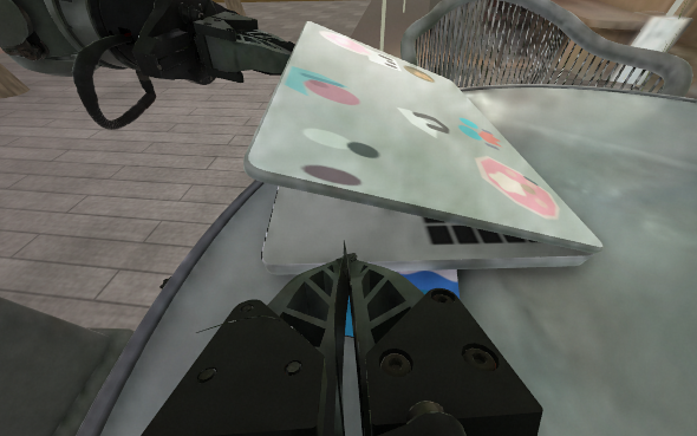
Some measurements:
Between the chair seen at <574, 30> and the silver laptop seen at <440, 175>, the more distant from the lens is the chair.
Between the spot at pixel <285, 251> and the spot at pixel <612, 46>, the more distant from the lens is the spot at pixel <612, 46>.
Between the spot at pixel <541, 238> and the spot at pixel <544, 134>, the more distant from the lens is the spot at pixel <544, 134>.
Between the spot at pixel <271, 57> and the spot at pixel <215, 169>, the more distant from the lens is the spot at pixel <215, 169>.
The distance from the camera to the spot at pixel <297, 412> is 0.034 m.
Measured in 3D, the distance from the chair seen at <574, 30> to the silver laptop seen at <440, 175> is 0.907 m.
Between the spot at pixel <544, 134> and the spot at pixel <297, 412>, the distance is 0.377 m.
